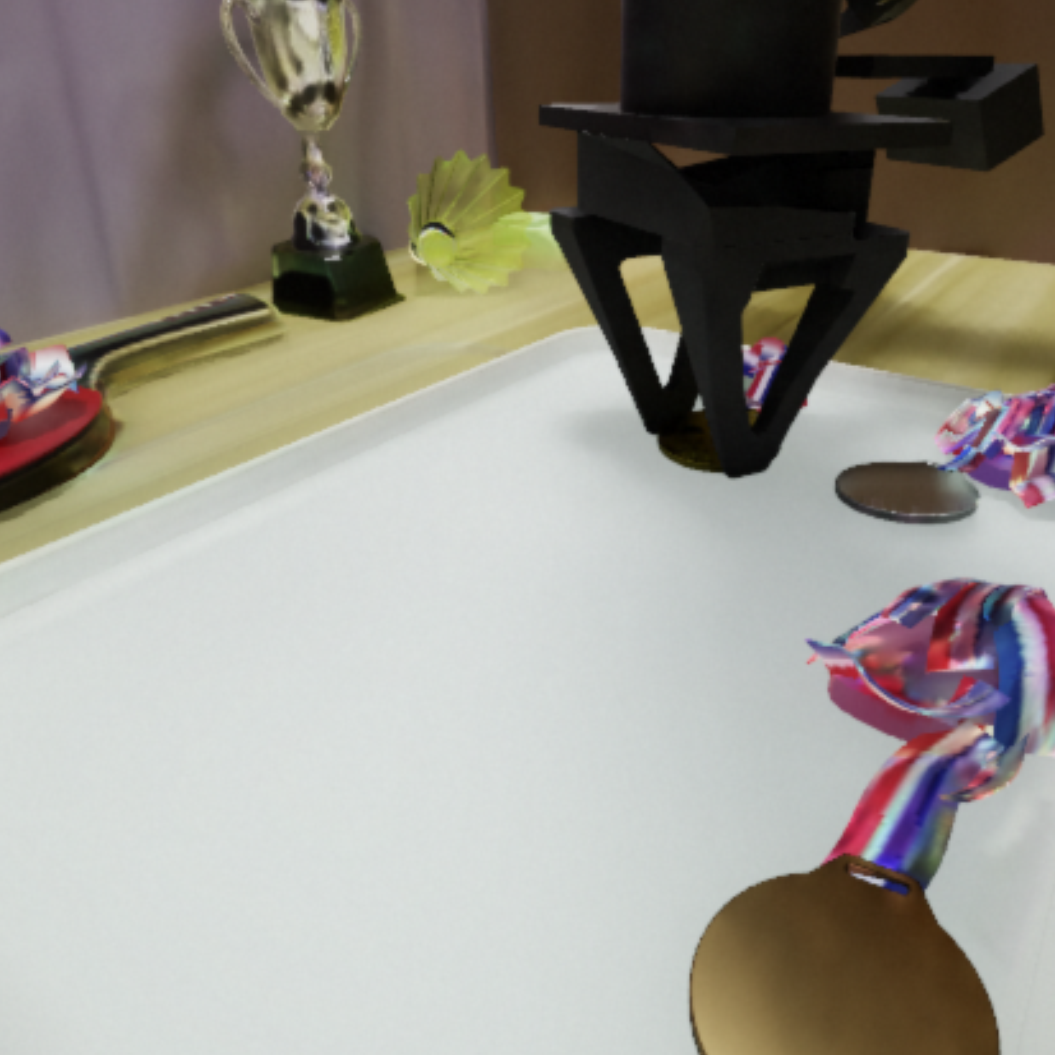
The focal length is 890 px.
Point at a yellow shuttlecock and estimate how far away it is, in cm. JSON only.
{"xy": [471, 249], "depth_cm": 53.7}
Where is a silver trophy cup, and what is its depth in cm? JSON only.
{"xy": [295, 70], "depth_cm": 39.9}
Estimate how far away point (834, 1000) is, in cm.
11.8
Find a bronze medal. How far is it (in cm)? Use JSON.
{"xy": [892, 1005], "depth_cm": 11.7}
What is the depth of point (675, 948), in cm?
12.9
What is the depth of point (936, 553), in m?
0.232
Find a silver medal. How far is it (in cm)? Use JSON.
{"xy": [1017, 461], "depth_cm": 25.6}
